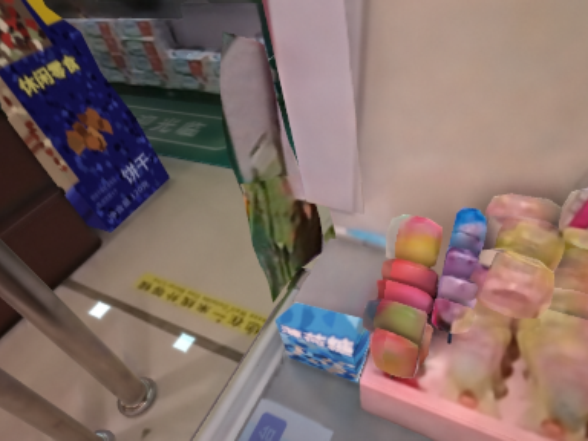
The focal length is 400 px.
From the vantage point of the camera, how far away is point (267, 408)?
15.61 inches

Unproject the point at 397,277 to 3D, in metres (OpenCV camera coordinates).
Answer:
(0.087, 0.048, 0.327)

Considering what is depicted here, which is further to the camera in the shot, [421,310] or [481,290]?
[421,310]

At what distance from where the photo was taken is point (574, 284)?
29.9 cm

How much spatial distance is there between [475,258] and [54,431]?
1.192 metres

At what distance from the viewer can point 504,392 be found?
299mm

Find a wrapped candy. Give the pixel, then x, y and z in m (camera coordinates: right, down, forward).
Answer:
(463, 268), at (0.132, 0.038, 0.300)

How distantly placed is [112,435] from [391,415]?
1.190m

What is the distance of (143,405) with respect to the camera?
4.240 ft

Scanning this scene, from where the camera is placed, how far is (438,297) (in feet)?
0.997

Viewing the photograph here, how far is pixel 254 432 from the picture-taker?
1.254 feet

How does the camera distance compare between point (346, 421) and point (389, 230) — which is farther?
point (346, 421)

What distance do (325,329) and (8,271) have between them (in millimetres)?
809

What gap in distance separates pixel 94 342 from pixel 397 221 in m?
1.040

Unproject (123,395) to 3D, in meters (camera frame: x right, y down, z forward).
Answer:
(-0.505, 0.525, 1.250)

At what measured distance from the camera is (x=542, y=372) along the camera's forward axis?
11.51 inches

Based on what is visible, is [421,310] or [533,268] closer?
[533,268]

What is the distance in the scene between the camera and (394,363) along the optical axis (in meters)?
0.309
